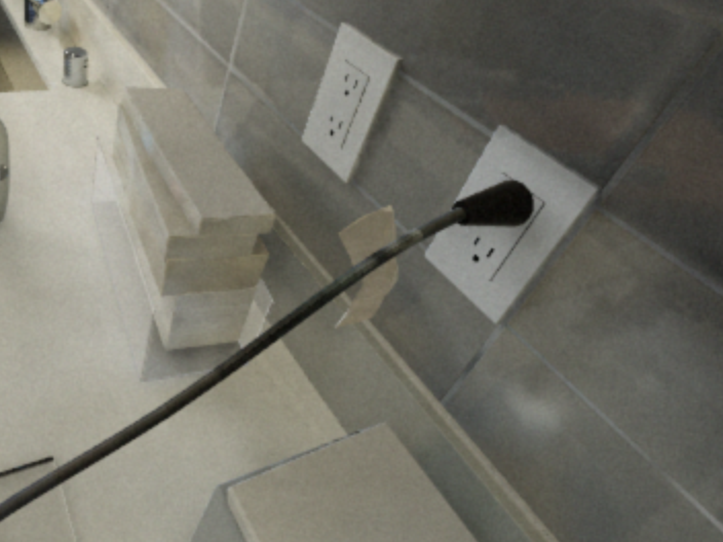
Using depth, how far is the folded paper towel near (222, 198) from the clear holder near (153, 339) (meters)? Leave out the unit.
0.140
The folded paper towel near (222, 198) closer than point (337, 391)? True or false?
true
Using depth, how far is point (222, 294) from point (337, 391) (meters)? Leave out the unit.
0.144
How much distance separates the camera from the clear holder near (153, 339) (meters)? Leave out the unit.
0.482
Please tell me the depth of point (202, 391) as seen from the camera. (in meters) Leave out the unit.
0.322
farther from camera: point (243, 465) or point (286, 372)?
point (286, 372)
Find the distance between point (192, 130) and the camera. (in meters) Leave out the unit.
0.550
